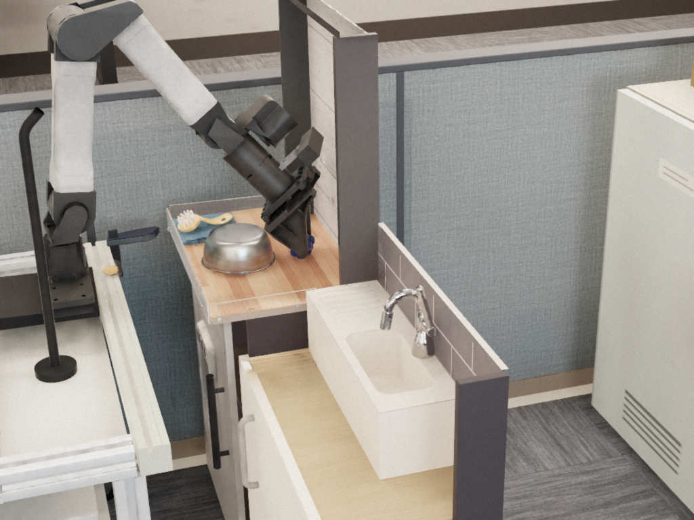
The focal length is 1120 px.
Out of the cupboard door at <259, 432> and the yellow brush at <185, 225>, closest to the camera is the cupboard door.
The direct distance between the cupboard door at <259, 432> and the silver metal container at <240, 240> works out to 33 centimeters.
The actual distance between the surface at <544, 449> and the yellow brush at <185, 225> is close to 86 centimeters.
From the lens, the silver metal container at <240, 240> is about 176 centimeters away.
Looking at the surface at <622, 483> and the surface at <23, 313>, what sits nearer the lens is the surface at <23, 313>.
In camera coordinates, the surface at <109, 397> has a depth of 152 centimeters.
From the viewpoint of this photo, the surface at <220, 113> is 167 centimeters away.
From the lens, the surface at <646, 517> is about 201 centimeters away.
